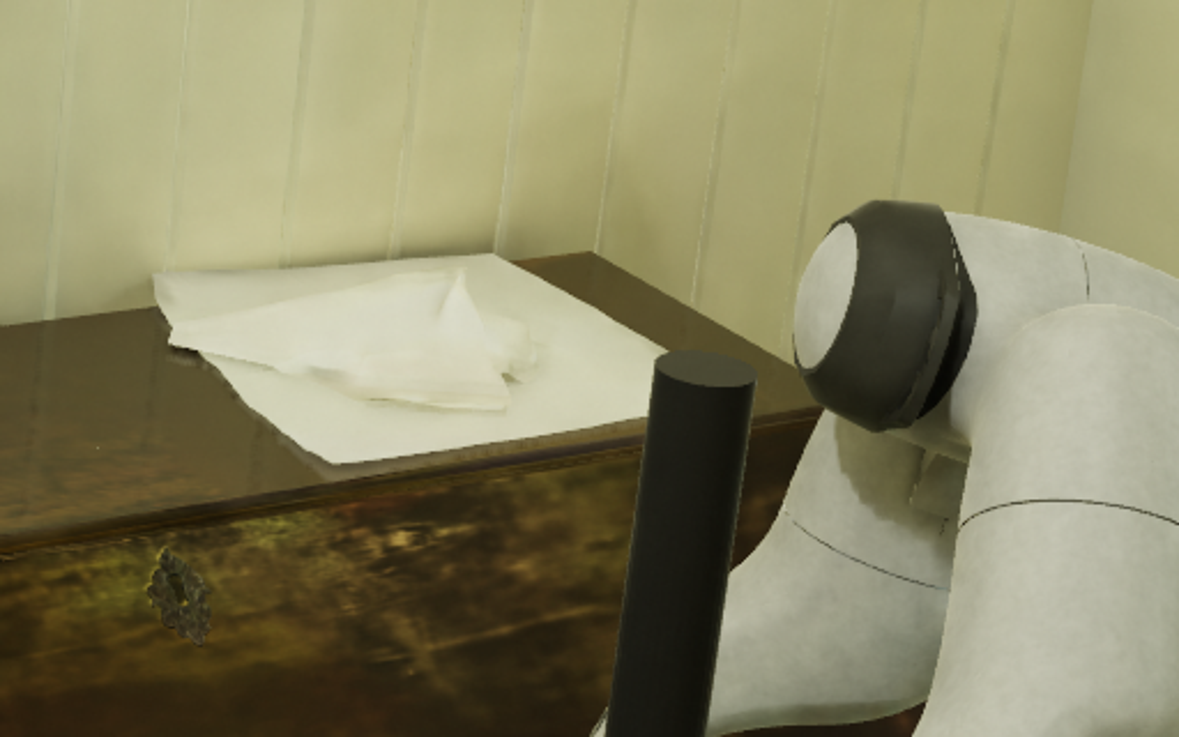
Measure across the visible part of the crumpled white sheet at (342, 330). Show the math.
Actual size ~ 20.5 cm
Opposite edges: (184, 321), (531, 342)
Apparent size = sqrt((531 - 184)**2 + (342 - 321)**2) = 348 px
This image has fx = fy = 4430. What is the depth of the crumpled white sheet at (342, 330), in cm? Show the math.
Distance from the camera = focal length * actual size / apparent size = 4430 * 20.5 / 348 = 261.0 cm
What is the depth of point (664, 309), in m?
2.762
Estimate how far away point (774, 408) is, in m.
2.627
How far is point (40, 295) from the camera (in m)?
2.629
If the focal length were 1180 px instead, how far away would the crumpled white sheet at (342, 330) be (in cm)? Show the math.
Distance from the camera = focal length * actual size / apparent size = 1180 * 20.5 / 348 = 69.5 cm
